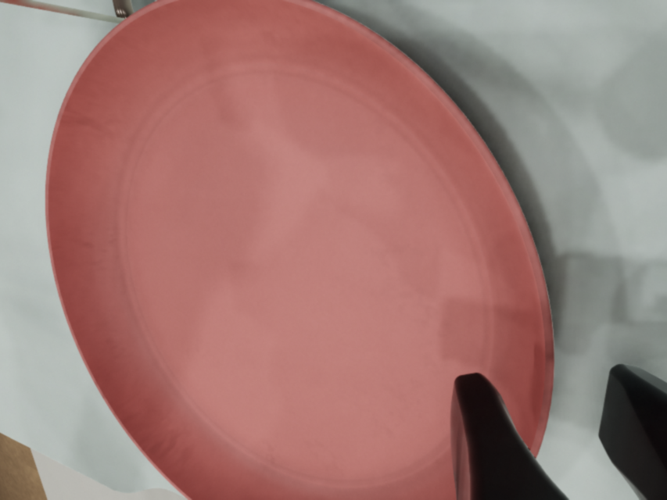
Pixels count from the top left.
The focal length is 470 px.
Q1. Depth estimate for the point at (498, 14), please.
A1. Its depth is about 119 millimeters.

Q2. The point at (665, 498) is how far from the point at (500, 494)?
A2. Approximately 46 millimeters.

Q3. how far away is the point at (500, 494) from the camera in this shot
A3. 65 millimeters or so.

